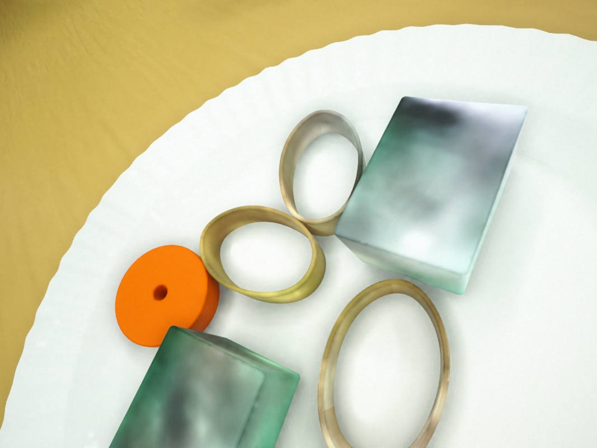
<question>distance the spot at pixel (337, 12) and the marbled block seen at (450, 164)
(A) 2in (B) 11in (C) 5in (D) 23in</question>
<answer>C</answer>
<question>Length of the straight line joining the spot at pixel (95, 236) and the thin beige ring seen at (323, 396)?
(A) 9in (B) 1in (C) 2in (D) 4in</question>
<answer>D</answer>
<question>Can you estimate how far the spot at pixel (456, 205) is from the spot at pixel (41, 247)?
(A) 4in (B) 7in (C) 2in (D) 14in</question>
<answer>B</answer>
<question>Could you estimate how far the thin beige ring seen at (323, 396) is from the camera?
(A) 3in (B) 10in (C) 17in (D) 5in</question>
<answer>A</answer>
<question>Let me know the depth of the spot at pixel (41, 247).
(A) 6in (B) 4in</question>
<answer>A</answer>
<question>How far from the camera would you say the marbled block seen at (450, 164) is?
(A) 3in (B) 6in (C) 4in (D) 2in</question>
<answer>A</answer>
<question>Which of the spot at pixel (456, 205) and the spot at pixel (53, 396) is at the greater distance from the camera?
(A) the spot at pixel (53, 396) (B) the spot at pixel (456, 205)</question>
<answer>A</answer>
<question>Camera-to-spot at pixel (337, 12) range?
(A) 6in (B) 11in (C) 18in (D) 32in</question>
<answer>A</answer>
